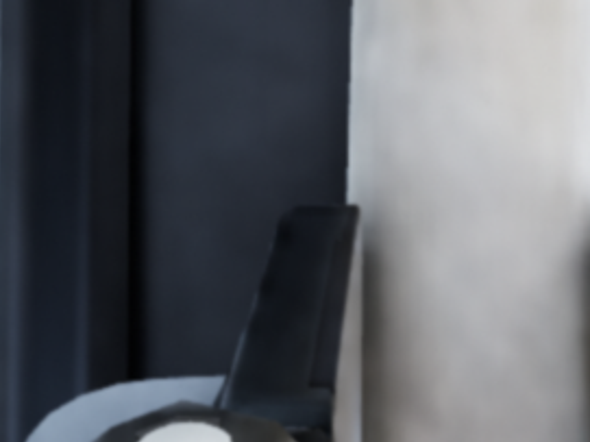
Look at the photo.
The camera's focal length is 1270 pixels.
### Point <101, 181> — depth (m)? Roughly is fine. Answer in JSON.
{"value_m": 0.15}

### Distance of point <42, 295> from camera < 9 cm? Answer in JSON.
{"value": false}

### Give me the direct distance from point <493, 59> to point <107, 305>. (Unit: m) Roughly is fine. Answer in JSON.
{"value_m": 0.06}

